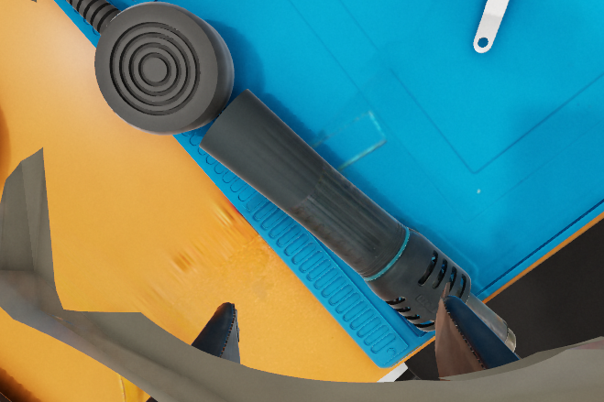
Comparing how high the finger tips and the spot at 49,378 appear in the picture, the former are higher.
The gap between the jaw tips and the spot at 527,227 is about 17 cm.
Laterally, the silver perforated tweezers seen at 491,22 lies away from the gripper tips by 8 cm right.
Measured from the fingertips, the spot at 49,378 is 24 cm away.
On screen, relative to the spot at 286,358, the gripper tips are higher.
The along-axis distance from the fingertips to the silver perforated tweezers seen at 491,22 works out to 15 cm.
